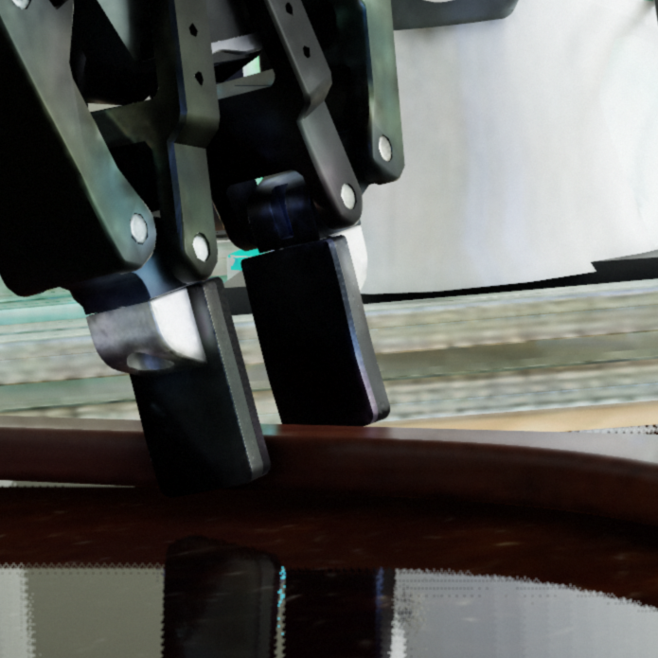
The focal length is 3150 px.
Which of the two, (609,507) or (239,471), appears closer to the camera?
(609,507)

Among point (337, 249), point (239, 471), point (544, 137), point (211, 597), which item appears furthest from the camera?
point (544, 137)

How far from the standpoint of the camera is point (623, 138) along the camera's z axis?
1.025 metres

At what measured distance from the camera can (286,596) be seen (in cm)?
51.8

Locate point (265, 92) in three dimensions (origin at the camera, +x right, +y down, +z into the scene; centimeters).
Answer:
(-1.2, -4.5, 60.6)

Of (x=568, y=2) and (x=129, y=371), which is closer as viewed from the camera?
(x=129, y=371)

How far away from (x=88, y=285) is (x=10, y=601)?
0.064 meters

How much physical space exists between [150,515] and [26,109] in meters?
0.092

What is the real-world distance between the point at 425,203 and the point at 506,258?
0.032 meters

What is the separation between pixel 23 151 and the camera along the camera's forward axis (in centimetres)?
54.5

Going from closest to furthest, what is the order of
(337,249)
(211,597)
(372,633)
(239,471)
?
(372,633) → (211,597) → (239,471) → (337,249)

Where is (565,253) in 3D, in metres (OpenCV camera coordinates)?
(0.076, -0.024, 1.011)

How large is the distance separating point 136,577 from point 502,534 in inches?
2.51

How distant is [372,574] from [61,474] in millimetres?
105

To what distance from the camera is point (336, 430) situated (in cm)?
59.4

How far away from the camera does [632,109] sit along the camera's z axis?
1.027 m

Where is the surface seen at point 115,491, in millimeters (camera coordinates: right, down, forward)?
(-42, 32, 619)

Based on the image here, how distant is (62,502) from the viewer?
0.614 meters

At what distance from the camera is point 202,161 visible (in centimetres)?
57.5

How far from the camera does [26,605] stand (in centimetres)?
53.0

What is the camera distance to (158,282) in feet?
1.860

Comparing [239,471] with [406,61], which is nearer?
[239,471]

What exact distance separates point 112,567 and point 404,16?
0.483 metres
